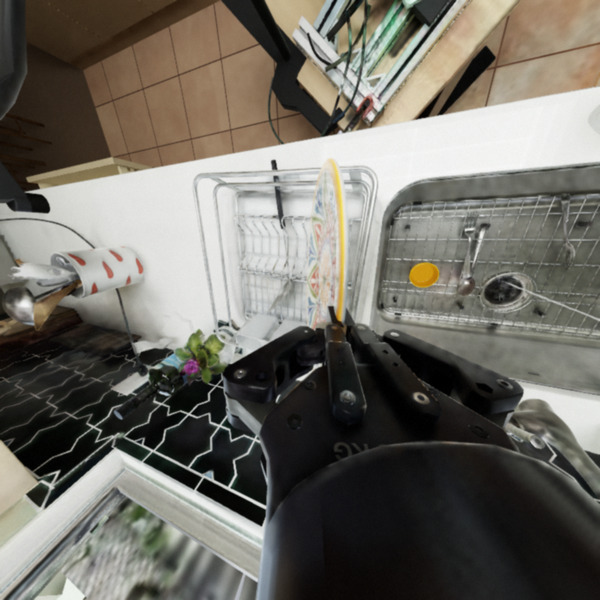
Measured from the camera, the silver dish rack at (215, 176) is 13.6 inches away.
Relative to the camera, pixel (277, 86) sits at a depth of 20.9 inches.
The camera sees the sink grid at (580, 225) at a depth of 18.1 inches.
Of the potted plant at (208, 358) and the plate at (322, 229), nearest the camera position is the plate.
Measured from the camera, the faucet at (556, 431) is 14.2 inches away.
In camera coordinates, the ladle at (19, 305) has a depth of 19.1 inches.
